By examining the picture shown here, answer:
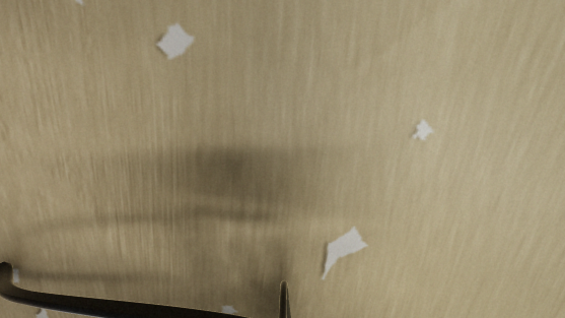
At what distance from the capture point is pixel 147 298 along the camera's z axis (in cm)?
18.6

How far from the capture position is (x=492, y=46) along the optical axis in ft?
0.397

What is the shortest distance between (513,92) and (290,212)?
98 mm

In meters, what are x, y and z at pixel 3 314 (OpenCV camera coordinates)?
(-0.152, 0.084, 0.199)

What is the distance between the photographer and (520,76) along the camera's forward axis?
12.5 cm

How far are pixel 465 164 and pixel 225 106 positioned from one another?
98mm

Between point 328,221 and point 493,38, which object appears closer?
point 493,38

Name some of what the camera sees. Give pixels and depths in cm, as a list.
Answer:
- dark glasses [27,298]: 14.5 cm

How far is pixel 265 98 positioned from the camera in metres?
0.135

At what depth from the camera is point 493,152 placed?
138 millimetres

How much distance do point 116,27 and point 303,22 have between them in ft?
0.218

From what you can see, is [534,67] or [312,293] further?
[312,293]

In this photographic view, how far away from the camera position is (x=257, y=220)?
0.160m

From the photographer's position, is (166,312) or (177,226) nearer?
(166,312)

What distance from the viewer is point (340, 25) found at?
122 millimetres

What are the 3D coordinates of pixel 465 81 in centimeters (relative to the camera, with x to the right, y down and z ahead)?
(6.6, -2.8, 12.7)

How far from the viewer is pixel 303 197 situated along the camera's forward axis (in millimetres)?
153
